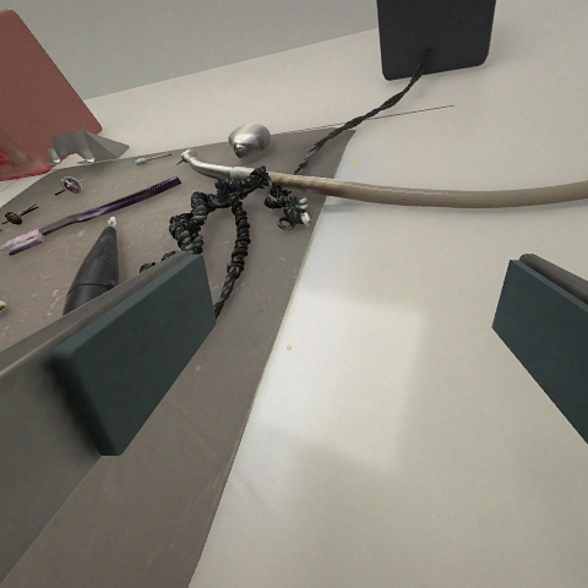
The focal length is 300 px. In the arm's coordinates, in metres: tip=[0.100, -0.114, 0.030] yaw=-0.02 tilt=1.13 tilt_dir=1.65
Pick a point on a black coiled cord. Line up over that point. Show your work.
Black coiled cord: at (289, 206)
Spot straight below the gripper: (379, 394)
Offset right in the picture: about -0.058 m
Offset up in the picture: about 0.141 m
Picture right, in the arm's axes = (cos(yaw), sin(yaw)) = (cos(-0.02), sin(-0.02)) = (1.000, -0.020)
Picture up, in the arm's axes = (-sin(yaw), cos(yaw)) = (0.020, 1.000)
Move = offset right * picture right + offset up * picture up = -0.058 * (1.000, -0.020) + 0.141 * (0.020, 1.000) = (-0.055, 0.142) m
New position = tip + move = (0.100, -0.114) + (-0.055, 0.142) = (0.045, 0.028) m
Distance to move = sqrt((-0.055)^2 + 0.142^2) = 0.152 m
Lined up already (within 0.02 m)? 0.152 >= 0.02, so no
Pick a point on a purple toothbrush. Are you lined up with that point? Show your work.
Purple toothbrush: at (92, 213)
Spot straight below the gripper: (379, 394)
Offset right in the picture: about -0.290 m
Offset up in the picture: about 0.204 m
Picture right, in the arm's axes = (cos(yaw), sin(yaw)) = (cos(-0.02), sin(-0.02)) = (1.000, -0.020)
Picture up, in the arm's axes = (-sin(yaw), cos(yaw)) = (0.020, 1.000)
Move = offset right * picture right + offset up * picture up = -0.290 * (1.000, -0.020) + 0.204 * (0.020, 1.000) = (-0.286, 0.210) m
New position = tip + move = (0.100, -0.114) + (-0.286, 0.210) = (-0.186, 0.096) m
Distance to move = sqrt((-0.286)^2 + 0.210^2) = 0.355 m
Lined up (within 0.02 m)? 0.355 >= 0.02, so no
